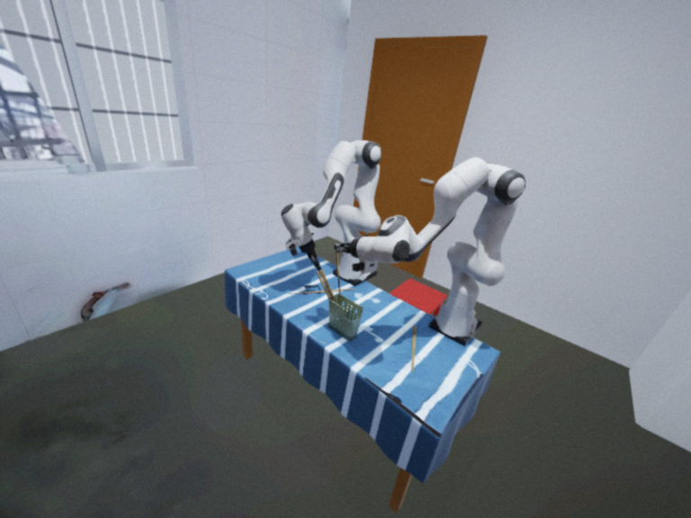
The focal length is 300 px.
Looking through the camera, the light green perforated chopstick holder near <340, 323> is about 1.23 meters away.
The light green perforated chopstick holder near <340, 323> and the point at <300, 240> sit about 0.41 meters from each other.
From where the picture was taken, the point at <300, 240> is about 1.33 meters away.
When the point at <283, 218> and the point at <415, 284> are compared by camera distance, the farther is the point at <415, 284>.
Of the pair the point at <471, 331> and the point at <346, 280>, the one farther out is the point at <346, 280>.
